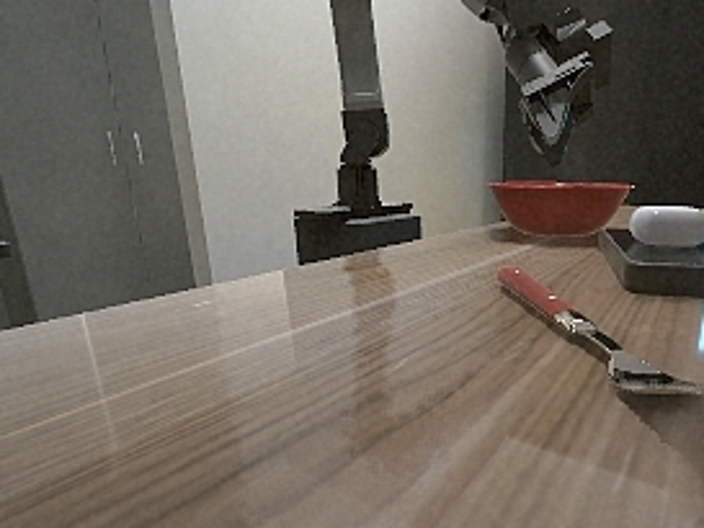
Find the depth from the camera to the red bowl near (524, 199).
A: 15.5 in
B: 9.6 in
A

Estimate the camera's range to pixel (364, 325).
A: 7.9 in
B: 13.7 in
A

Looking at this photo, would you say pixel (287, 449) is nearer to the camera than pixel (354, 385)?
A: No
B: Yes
B

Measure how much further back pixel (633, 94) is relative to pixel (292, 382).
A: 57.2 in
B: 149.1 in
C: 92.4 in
A

